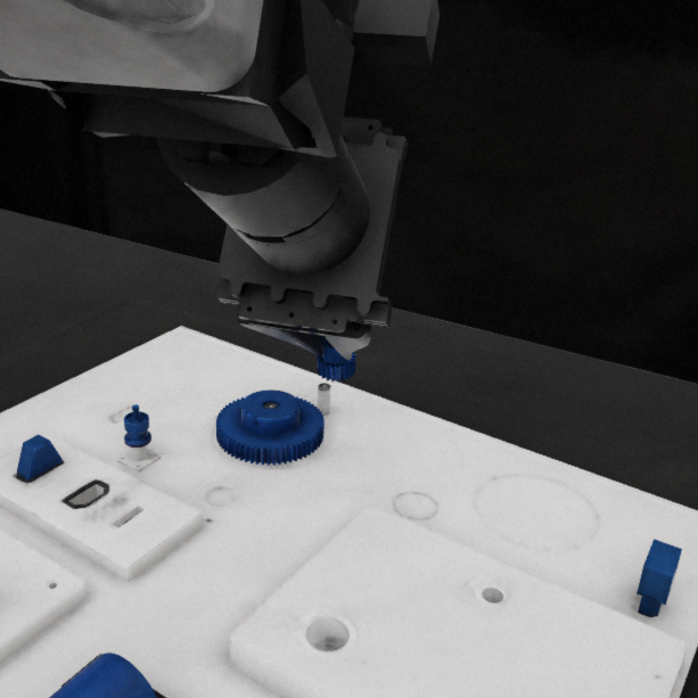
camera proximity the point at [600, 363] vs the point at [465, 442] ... point at [465, 442]
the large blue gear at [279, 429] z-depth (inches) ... 18.2
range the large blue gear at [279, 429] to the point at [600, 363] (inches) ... 10.2
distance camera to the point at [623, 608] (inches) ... 14.6
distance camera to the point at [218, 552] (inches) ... 15.3
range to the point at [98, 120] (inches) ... 9.1
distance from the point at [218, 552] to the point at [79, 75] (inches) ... 10.3
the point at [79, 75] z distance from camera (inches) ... 7.1
